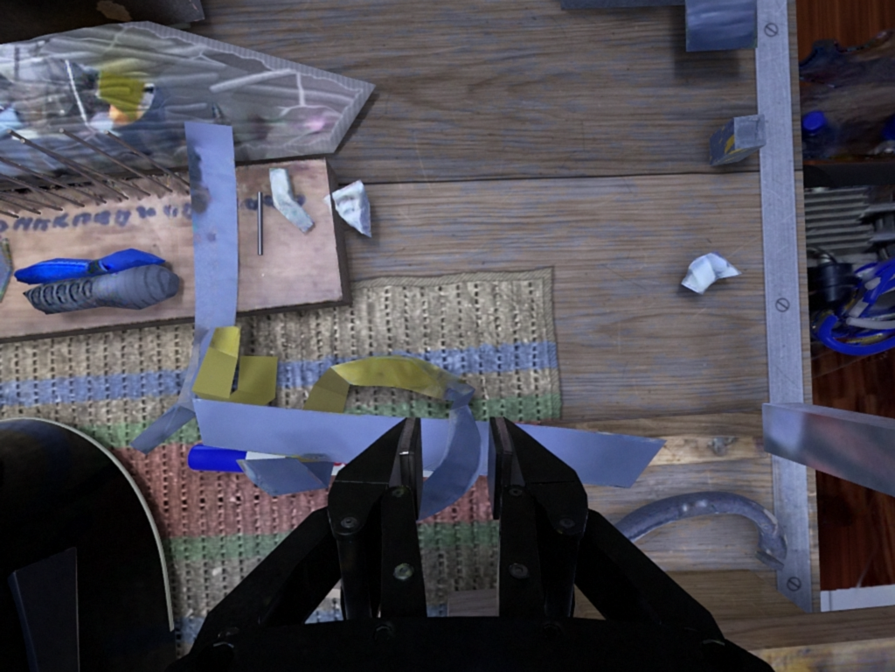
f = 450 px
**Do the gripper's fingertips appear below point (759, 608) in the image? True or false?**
False.

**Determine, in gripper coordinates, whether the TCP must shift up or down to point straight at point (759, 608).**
Down.

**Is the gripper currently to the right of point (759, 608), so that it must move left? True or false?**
False.

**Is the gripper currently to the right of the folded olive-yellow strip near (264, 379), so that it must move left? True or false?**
True.

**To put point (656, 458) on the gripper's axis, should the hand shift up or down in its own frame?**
Down.

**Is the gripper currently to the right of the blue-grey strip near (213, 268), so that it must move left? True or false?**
True.

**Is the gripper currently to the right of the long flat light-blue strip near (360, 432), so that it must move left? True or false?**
True.

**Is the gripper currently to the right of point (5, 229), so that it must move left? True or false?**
True.

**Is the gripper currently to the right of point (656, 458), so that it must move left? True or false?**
False.

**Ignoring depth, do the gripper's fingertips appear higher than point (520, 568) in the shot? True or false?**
True.

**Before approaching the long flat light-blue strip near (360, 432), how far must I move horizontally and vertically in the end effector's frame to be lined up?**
4.3 cm left, 1.6 cm down.

